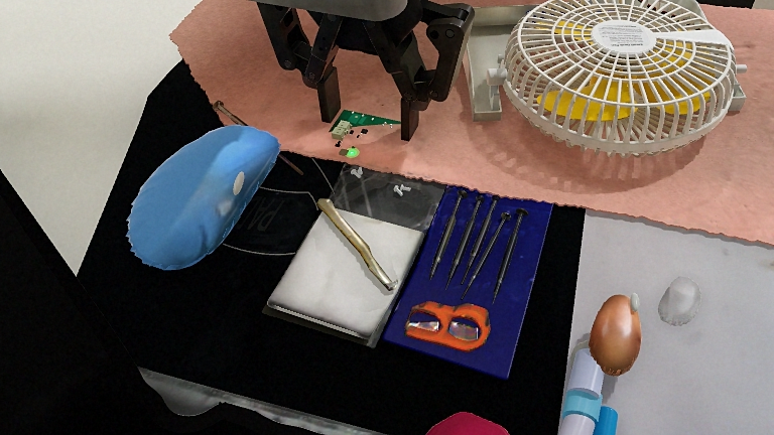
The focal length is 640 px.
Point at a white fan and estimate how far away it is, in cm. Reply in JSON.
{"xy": [664, 63], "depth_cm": 46.4}
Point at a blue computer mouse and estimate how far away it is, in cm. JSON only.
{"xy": [165, 229], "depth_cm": 39.4}
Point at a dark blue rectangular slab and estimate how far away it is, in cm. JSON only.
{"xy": [503, 322], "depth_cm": 35.3}
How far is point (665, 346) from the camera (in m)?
0.346
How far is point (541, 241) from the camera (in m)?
0.394
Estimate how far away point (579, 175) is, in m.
0.433
